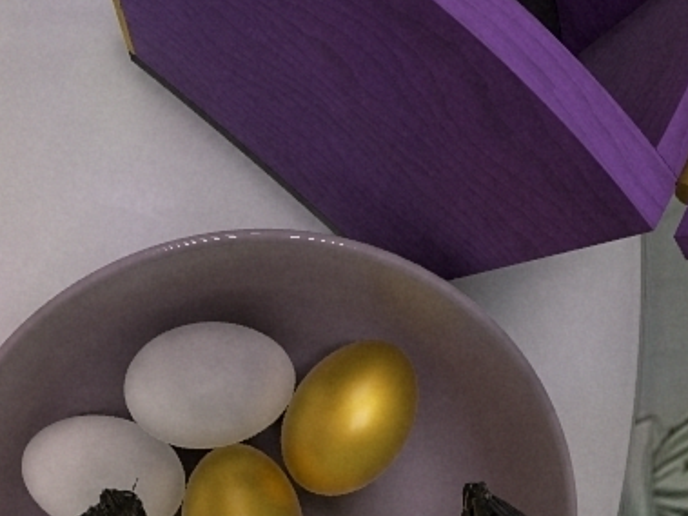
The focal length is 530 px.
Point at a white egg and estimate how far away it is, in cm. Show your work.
Pixel: (171, 387)
Opposite edges: (125, 385), (293, 385)
Span in pixels = 293 − 125 = 168 px
True span ≈ 5.6 cm
Depth = focal length × true span / span in pixels = 530 × 5.6 / 168 = 17.7 cm
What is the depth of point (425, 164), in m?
0.119
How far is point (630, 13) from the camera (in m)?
0.169
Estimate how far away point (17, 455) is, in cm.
16.9
